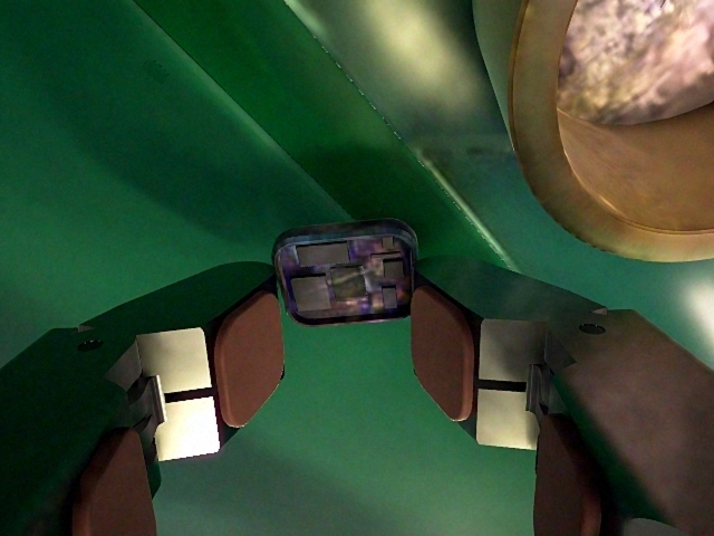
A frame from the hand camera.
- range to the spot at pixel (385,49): 153 mm
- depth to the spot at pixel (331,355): 243 mm
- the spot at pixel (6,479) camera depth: 76 mm
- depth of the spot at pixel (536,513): 100 mm
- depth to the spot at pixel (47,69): 160 mm
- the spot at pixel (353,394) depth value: 261 mm
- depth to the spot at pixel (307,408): 268 mm
